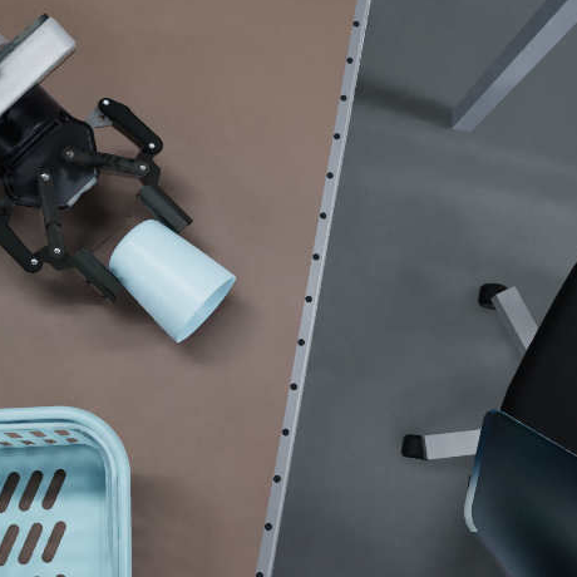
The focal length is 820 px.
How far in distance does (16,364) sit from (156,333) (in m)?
0.12

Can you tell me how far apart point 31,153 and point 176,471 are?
279 mm

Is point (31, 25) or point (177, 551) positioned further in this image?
point (177, 551)

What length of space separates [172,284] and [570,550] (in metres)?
0.50

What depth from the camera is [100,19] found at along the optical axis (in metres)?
0.75

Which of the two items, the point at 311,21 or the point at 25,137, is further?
the point at 311,21

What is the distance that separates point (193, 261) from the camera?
0.64 m

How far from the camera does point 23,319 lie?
0.69 m

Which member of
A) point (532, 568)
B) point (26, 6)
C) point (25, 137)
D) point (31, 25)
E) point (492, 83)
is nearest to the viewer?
point (31, 25)

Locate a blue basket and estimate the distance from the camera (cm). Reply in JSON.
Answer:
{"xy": [90, 473], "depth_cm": 66.8}

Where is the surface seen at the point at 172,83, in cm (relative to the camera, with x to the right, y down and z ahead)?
(-10.6, -18.7, 74.5)

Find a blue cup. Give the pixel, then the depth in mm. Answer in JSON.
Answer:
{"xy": [163, 290], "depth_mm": 632}

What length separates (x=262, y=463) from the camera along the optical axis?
27.23 inches

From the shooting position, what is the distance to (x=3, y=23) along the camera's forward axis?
732 mm

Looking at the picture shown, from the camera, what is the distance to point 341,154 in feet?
2.48

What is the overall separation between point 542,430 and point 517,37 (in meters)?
0.66

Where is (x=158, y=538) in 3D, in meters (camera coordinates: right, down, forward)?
(-0.105, 0.203, 0.668)

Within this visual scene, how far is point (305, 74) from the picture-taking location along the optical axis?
766mm

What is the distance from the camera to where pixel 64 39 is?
558mm
